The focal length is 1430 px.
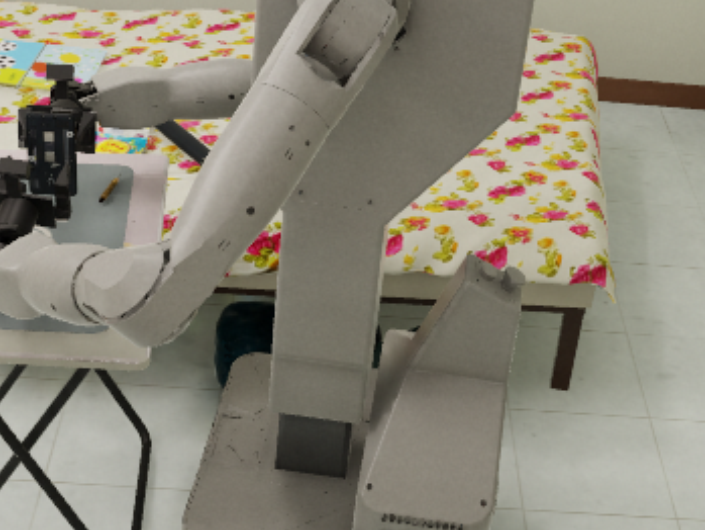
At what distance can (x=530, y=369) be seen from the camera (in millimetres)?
3179

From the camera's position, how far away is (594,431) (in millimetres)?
3016

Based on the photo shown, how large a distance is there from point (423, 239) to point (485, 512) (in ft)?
2.289

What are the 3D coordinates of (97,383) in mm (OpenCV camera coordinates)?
(-524, 241, 3016)

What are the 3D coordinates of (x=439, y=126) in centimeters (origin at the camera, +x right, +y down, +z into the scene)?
(12.6, -20.0, 205.2)

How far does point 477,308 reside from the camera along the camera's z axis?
7.453ft

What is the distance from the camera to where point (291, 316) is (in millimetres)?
2265

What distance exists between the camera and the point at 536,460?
9.601 feet

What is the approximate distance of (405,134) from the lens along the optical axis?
6.777ft

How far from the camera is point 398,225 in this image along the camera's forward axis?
2835 mm

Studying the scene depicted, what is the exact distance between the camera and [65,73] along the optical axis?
229.0 cm

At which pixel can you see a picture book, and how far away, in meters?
[11, 71], 3.297 meters

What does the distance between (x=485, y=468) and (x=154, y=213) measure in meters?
0.709
